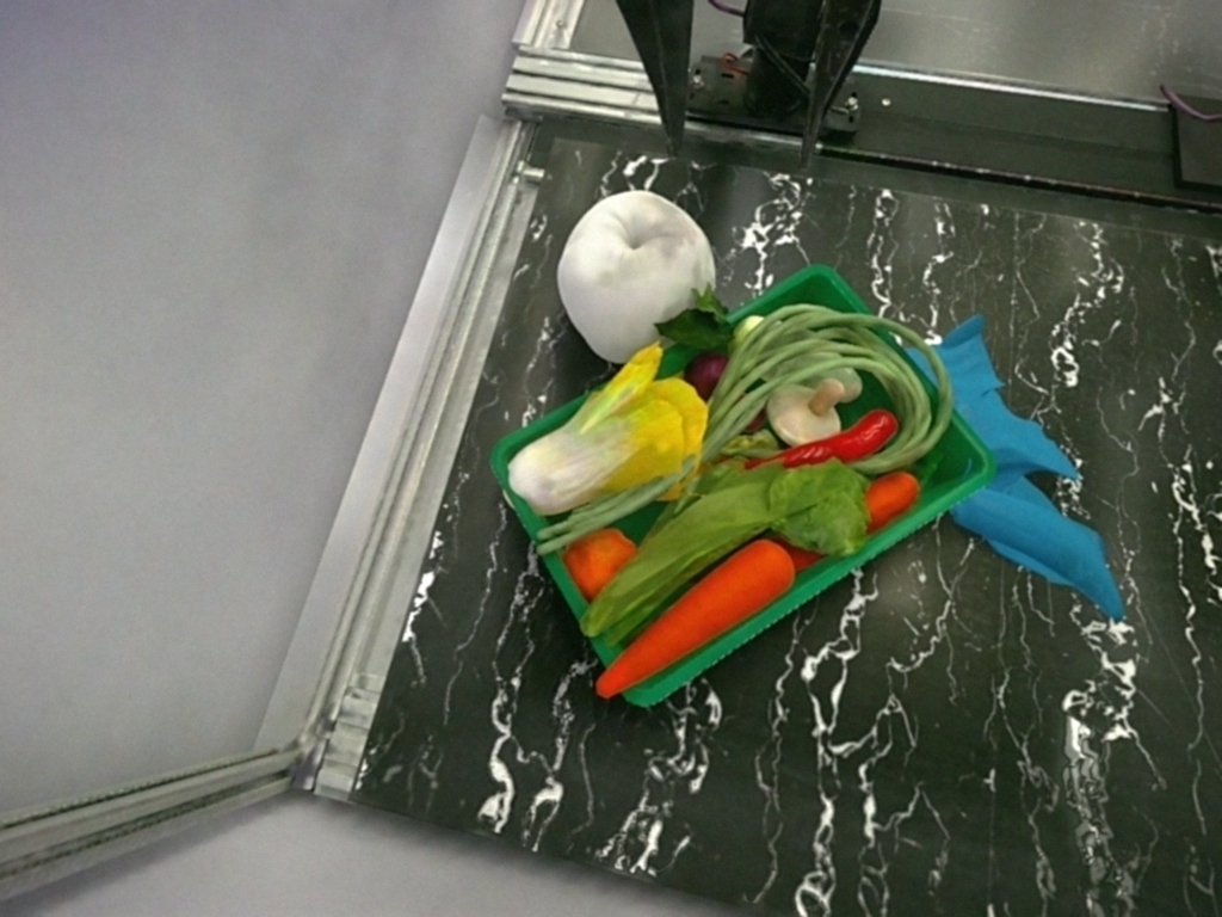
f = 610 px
What is the Euclidean distance between the green vegetable at 809,529 and the orange carrot at 727,584, in centimetres? Leave out the unit.
8.2
How far is the green leafy vegetable at 708,519 from me, looking through this camera, in centimetres? Leave out the unit.
48.8
would the orange carrot at 727,584 be more than 2 cm across
Return a boolean.
true
